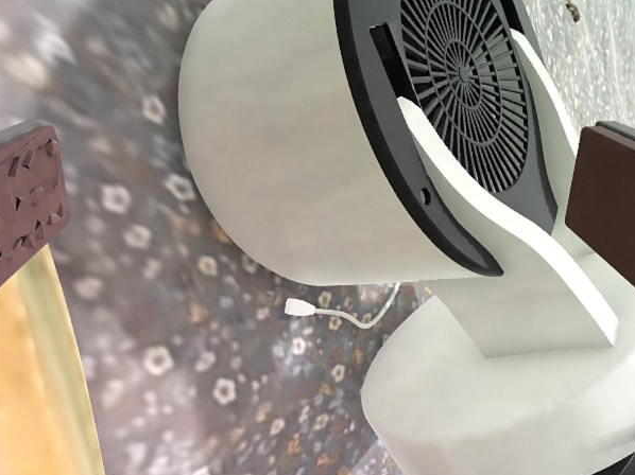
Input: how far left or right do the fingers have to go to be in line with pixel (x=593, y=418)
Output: Around 4.5 in to the right.
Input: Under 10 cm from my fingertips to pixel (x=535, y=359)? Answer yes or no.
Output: No.
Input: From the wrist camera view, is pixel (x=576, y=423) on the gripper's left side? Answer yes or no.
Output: No.
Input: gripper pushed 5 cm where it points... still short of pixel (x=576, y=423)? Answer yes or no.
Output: Yes.
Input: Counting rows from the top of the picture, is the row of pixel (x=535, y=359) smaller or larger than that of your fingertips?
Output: The row number is larger for pixel (x=535, y=359).
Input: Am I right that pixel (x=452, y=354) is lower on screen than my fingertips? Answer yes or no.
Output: Yes.
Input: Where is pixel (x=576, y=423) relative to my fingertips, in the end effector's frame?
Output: You'd move 4.2 in to the right, 5.2 in down and 3.0 in forward.
